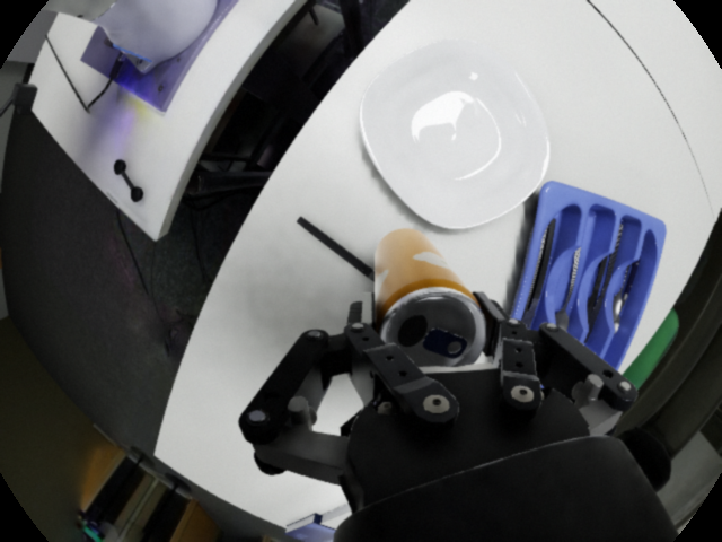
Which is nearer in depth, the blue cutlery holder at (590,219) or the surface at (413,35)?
surface at (413,35)
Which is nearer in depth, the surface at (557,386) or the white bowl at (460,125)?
surface at (557,386)
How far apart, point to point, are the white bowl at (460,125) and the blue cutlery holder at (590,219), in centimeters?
23.6
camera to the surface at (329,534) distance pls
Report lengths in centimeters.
59.2
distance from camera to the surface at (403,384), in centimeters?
7.9
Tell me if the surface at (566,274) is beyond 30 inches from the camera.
no
